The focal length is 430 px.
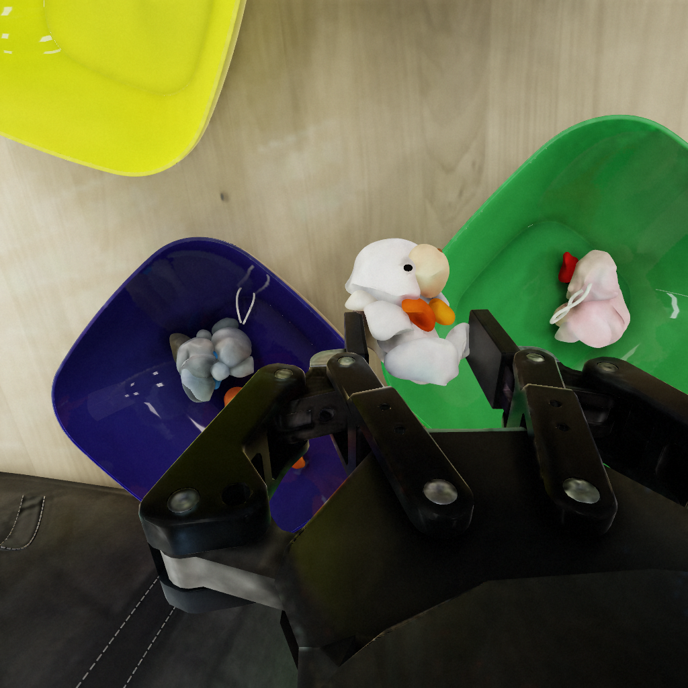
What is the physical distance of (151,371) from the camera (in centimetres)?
34.4

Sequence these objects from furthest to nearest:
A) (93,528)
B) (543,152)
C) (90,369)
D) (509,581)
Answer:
(93,528)
(90,369)
(543,152)
(509,581)

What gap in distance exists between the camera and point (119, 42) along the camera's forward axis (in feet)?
0.914

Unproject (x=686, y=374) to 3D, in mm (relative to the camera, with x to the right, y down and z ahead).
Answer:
(223, 20, 279)

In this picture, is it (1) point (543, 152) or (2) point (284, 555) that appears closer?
(2) point (284, 555)

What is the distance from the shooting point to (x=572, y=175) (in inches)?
10.10

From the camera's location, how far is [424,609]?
65 mm

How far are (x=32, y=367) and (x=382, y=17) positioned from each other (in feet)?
1.273

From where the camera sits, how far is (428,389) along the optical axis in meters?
0.291

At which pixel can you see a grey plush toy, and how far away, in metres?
(193,360), 0.306 metres

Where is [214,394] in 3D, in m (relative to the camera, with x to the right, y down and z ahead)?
(-0.110, 0.043, 0.365)

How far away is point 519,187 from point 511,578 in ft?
0.767

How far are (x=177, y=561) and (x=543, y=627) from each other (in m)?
0.066

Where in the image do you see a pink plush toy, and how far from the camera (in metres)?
[600,314], 0.277 metres

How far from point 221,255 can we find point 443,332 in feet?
0.541

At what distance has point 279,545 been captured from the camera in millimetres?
82

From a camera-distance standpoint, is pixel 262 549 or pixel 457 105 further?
pixel 457 105

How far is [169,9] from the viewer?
10.62 inches

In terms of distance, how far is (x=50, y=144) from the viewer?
23.7cm

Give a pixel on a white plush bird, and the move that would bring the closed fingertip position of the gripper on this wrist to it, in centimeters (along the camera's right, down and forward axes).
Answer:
(414,349), offset (-0.4, 0.7, -3.0)
